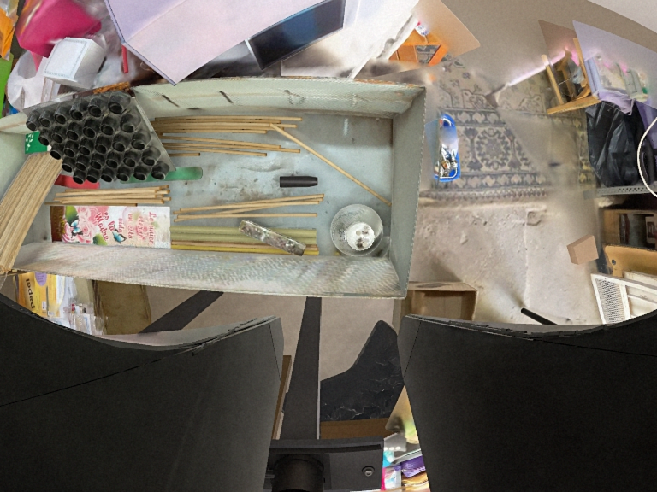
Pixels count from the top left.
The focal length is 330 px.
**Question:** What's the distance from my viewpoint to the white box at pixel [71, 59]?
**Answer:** roughly 209 mm

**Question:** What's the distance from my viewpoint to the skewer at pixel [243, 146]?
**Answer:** roughly 287 mm

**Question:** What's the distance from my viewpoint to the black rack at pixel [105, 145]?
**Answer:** roughly 239 mm

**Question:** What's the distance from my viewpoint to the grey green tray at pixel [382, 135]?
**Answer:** roughly 287 mm

